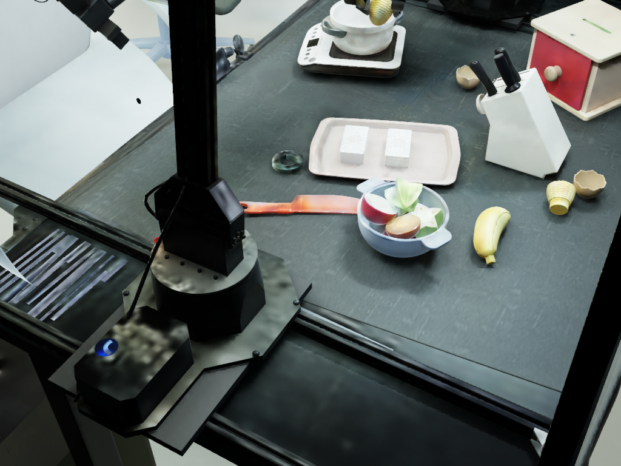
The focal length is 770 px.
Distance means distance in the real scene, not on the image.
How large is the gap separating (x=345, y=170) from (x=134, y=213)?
12.42 inches

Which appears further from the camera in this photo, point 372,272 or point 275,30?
point 275,30

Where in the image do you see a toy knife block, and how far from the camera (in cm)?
[544, 139], 109.5 cm

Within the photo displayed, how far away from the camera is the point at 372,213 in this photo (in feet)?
3.238

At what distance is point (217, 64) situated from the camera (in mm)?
1325

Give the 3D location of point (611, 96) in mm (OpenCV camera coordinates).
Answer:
(489, -222, 1252)

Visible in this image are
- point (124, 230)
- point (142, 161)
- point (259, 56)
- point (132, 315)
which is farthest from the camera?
point (259, 56)

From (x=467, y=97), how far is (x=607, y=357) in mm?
894

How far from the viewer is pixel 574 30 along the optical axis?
4.028 ft

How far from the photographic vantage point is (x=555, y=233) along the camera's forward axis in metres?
1.049

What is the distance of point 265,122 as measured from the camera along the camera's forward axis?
1254mm

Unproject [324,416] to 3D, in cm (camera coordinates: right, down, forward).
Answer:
(1.5, 20.1, 84.4)

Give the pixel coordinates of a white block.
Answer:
[355,143]

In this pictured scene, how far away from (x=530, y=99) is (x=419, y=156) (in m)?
0.185

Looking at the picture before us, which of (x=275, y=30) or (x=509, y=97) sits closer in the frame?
(x=509, y=97)

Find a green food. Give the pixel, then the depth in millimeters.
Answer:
[407, 196], 1020 millimeters

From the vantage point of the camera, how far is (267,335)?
34.97 inches

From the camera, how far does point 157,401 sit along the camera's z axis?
2.678 feet

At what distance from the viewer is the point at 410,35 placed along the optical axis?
57.27 inches

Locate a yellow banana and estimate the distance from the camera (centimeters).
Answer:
[491, 226], 101.2 centimeters

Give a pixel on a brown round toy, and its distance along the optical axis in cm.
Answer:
(589, 188), 110.8 cm

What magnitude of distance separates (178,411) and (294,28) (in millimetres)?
890

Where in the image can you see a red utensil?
[337, 204]
